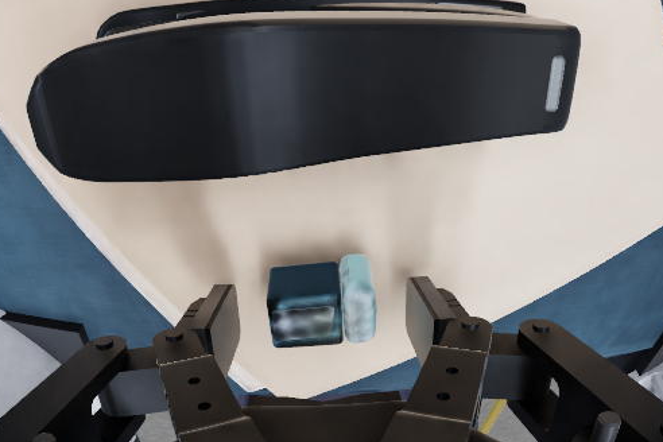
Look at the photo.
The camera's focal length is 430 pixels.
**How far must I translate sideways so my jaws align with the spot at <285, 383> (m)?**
0.017 m to the left

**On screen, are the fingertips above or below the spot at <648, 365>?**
above

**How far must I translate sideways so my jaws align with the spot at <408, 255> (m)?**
0.032 m to the right

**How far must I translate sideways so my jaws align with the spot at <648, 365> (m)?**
0.213 m to the right

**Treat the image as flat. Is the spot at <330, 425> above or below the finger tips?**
below

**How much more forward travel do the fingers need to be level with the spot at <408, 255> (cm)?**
~0.8 cm

